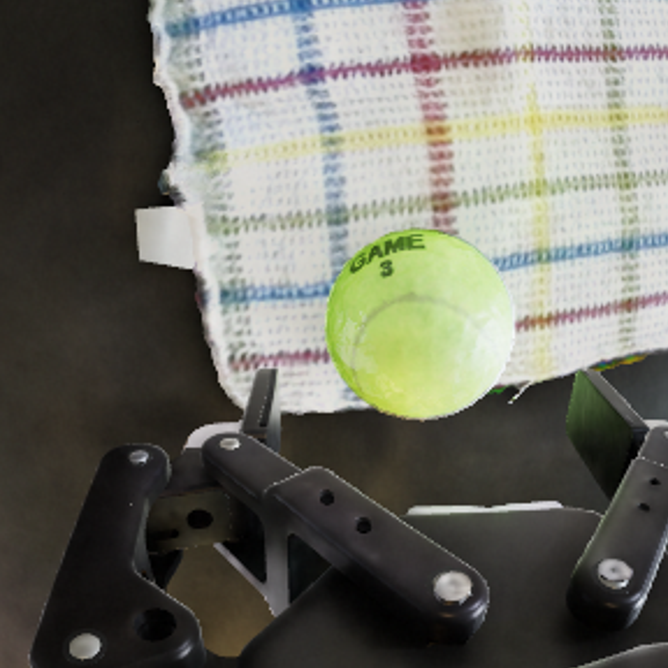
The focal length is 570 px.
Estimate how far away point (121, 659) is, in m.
0.06
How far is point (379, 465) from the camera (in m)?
0.27
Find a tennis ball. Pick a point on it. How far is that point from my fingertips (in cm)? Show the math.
Where the fingertips would meet: pixel (422, 383), depth ≈ 17.2 cm
Tennis ball: pixel (409, 342), depth ≈ 17.2 cm
Forward = object depth - fingertip depth = 17.2 - 17.2 = 0.0 cm
Right of the fingertips ≈ -0.4 cm
Down from the fingertips ≈ -1.3 cm
Straight-line distance = √(forward² + right² + down²) = √(0.0² + (-0.4)² + (-1.3)²) = 1.4 cm
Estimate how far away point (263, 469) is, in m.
0.10
